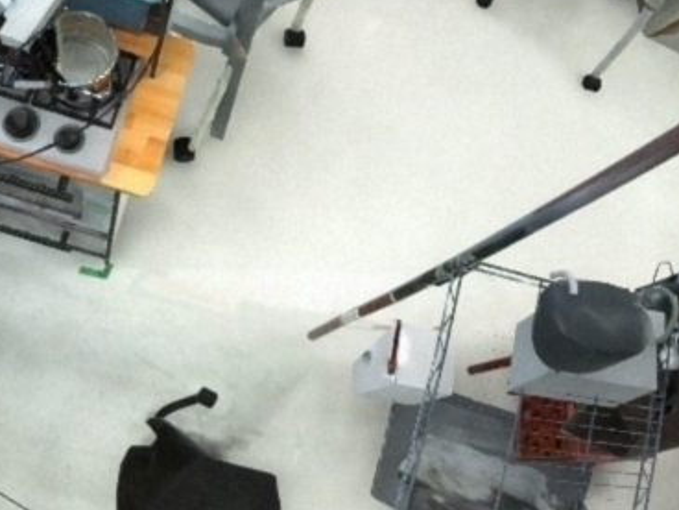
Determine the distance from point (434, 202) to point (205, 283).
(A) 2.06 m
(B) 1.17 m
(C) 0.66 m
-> C
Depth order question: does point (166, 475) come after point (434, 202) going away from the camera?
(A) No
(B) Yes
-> A
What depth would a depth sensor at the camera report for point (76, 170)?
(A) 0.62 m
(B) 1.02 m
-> B
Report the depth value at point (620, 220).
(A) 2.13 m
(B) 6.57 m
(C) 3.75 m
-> A
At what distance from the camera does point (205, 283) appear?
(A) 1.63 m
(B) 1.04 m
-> A
